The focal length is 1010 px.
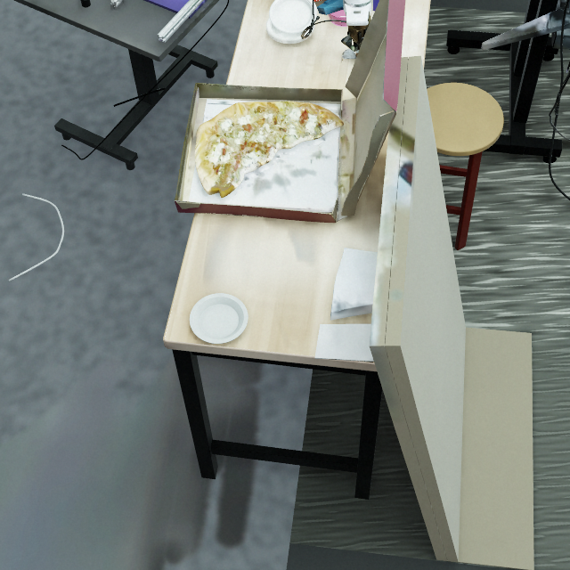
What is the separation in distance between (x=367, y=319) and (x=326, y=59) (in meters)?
0.964

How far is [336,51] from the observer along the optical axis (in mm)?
3195

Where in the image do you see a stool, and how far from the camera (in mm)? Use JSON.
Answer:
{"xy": [460, 120], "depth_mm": 3457}

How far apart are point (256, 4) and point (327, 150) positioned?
68.0 cm

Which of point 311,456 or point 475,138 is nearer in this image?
point 311,456

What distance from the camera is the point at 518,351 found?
11.933ft

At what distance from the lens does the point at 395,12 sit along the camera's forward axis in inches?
103.61

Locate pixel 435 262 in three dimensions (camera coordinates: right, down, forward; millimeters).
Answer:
(423, -64, 2835)

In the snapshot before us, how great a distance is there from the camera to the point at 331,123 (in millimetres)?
3002

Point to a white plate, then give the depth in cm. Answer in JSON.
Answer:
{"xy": [206, 319], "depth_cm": 265.3}

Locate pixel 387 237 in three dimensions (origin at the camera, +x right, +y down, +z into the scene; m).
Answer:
(0.236, -0.109, 2.321)

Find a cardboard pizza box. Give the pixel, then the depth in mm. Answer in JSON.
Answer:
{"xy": [362, 131], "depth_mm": 2876}

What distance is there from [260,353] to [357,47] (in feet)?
3.481

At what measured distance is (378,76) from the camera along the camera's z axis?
2.815 metres

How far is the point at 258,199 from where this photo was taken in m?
2.864

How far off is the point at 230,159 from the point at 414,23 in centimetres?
81.7

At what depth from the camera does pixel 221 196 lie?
9.375 ft

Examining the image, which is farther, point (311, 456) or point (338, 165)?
point (311, 456)

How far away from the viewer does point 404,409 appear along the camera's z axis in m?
2.391
